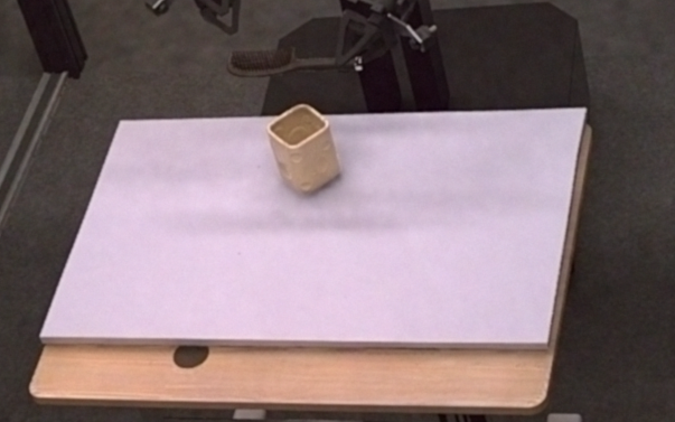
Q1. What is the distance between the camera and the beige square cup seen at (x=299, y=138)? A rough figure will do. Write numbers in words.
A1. Three hundred forty-eight centimetres.

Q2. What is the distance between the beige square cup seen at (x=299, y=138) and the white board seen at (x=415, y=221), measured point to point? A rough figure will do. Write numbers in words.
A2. Twenty-five centimetres.

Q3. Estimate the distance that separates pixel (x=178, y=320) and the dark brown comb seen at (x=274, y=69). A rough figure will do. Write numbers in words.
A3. Forty-one centimetres.

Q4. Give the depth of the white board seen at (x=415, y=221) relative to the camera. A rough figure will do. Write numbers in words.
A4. Three hundred thirty-seven centimetres.

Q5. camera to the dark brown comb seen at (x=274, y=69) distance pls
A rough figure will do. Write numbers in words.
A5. Three hundred thirty-one centimetres.

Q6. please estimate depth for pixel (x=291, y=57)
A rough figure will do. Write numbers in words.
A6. Three hundred thirty-one centimetres.

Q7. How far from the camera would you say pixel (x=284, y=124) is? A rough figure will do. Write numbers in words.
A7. Three hundred forty-five centimetres.

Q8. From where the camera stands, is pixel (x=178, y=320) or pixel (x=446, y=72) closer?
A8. Pixel (x=178, y=320).

